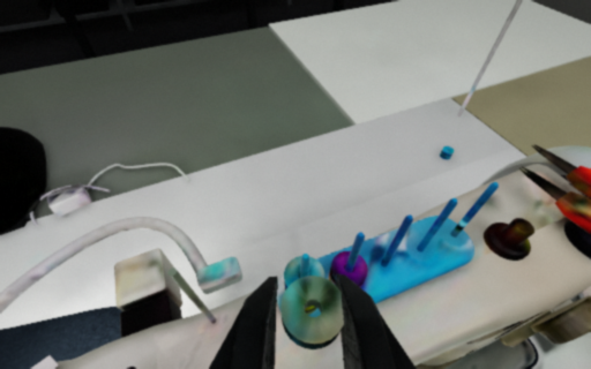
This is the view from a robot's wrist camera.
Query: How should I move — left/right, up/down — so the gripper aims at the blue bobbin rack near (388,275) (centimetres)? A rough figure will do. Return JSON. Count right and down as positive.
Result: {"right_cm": 5, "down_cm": 6}
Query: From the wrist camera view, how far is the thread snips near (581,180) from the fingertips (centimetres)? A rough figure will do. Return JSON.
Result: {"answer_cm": 23}
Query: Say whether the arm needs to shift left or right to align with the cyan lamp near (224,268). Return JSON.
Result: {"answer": "left"}
